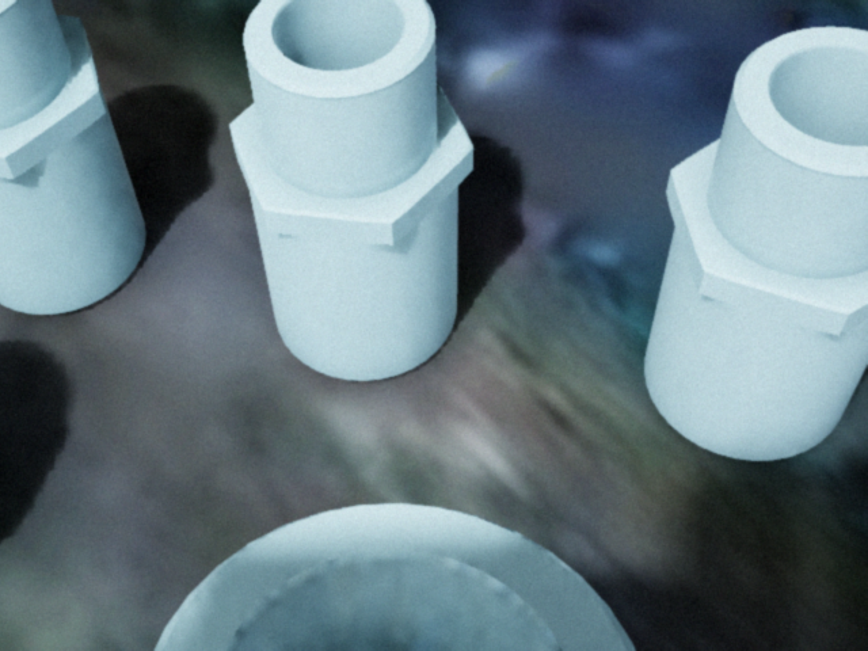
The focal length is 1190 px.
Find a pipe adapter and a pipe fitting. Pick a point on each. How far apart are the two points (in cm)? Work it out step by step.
Pipe adapter: pixel (347, 229), depth: about 16.3 cm
Pipe fitting: pixel (7, 110), depth: about 17.4 cm
Gap across the image: about 5.3 cm
Depth gap = 17.4 - 16.3 = 1.1 cm
Total distance = sqrt(gap across the image^2 + depth gap^2) = sqrt(5.3^2 + 1.1^2) = 5.4 cm
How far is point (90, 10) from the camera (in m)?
0.257
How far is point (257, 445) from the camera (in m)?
0.190
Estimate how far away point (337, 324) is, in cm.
18.3
